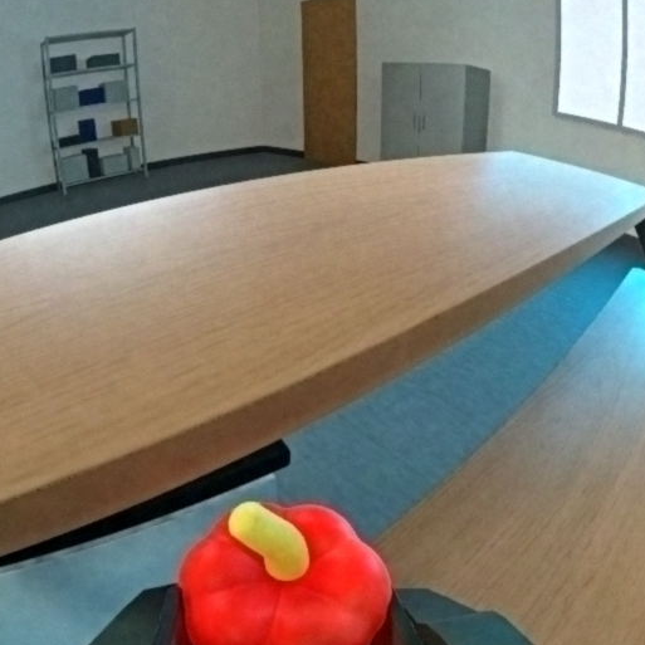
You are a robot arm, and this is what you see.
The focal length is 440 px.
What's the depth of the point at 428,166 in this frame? 402 mm
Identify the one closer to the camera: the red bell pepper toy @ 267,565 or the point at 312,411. The red bell pepper toy @ 267,565
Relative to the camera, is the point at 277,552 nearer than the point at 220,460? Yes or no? Yes
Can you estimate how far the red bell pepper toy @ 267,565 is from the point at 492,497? 164 mm
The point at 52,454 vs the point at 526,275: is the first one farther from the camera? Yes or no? No
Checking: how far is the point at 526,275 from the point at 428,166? 255 mm
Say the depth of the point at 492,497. 200 mm
